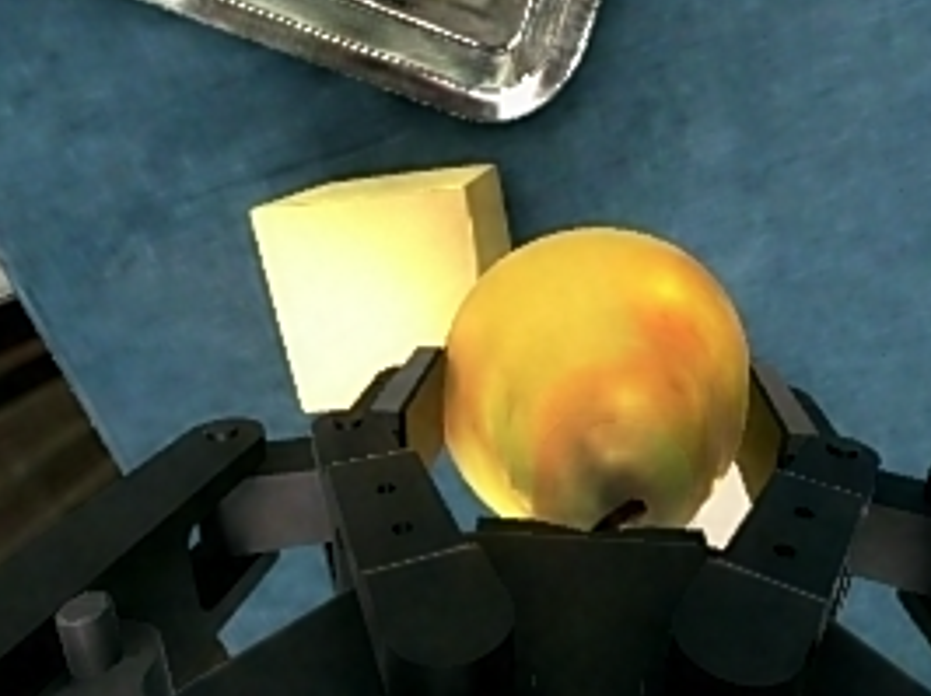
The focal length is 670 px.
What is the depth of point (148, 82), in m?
0.259
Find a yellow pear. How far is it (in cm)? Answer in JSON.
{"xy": [642, 417], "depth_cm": 10.2}
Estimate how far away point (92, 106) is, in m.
0.263
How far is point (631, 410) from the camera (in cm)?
10.2
